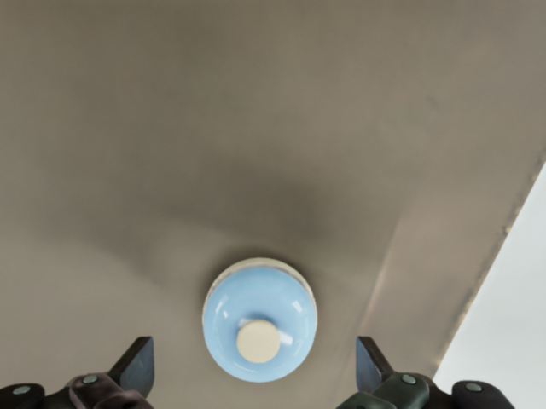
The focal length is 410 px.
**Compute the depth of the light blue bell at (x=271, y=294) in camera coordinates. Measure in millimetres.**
Estimated at 203 mm.

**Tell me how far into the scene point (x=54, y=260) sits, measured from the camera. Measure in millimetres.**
Around 236 mm.

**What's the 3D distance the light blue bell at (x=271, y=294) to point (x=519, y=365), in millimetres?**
My estimate is 163 mm.

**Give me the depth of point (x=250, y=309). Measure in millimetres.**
The camera is 201 mm from point (x=250, y=309).

